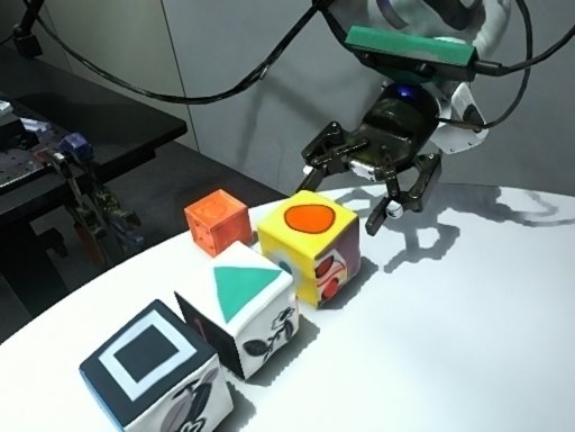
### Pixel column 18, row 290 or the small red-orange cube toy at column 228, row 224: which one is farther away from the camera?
Pixel column 18, row 290.

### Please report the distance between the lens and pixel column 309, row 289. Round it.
0.42 m.

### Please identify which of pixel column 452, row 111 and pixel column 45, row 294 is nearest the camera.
Pixel column 452, row 111.

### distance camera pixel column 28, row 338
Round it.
0.44 m.

